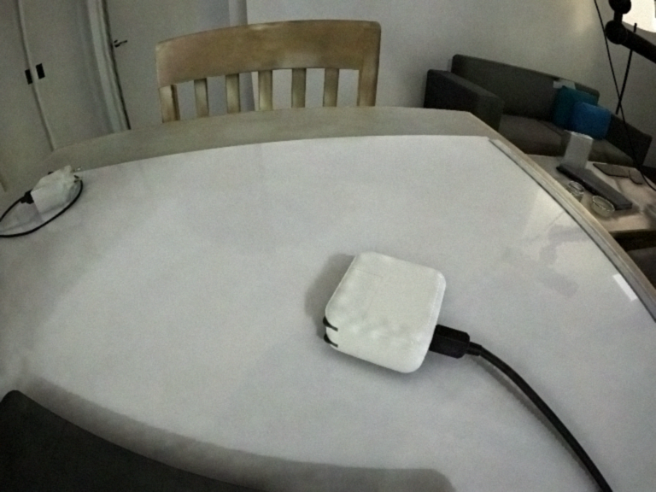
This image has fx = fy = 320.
distance from the white charger at 393,333 to the black charging cable at 594,472 is roughly eleven centimetres
The distance separating the chair at 191,56 and the spot at pixel 330,39 is roughly twenty-seven centimetres.
Seen from the camera, the black charging cable at 594,472 lies at a depth of eight centimetres.
The photo places the white charger at 393,333 at a depth of twelve centimetres.
The camera sees the chair at 191,56 at a depth of fifty centimetres.
The depth at the spot at pixel 42,216 is twenty-four centimetres.
Comparing the spot at pixel 216,407 with the spot at pixel 330,39, the object at greater depth is the spot at pixel 330,39.
Of the spot at pixel 503,399 and the spot at pixel 266,487, the one sitting further away is the spot at pixel 503,399.
